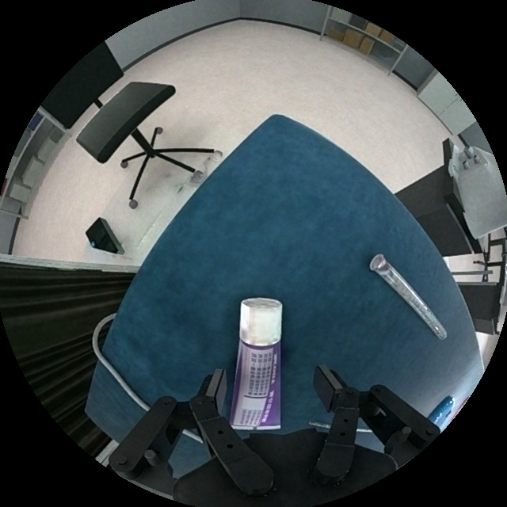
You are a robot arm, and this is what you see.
Break down the path from the hand to the point at (238, 163) into its three gripper-frame parts.
=> left by 3 cm, up by 19 cm and forward by 3 cm
Are the gripper fingertips closer than 20 cm to the clear tube located at (397, 281)? Answer yes or no.
=> yes
what's the forward distance to the white power strip cable located at (94, 337) from the fingertips along the tool axis
=> approximately 3 cm
What's the depth to the point at (306, 225)?
=> approximately 16 cm
Tell me how to nudge the arm so it's aiming right at the point at (163, 380).
=> left by 11 cm and down by 4 cm
Exercise: find the lateral displacement from the fingertips to the white power strip cable located at (94, 337).
=> left by 22 cm
Give the horizontal offset in the image from the fingertips to the point at (306, 225).
=> right by 4 cm
Estimate how much forward motion is left before the fingertips come level with the point at (163, 380).
=> approximately 3 cm
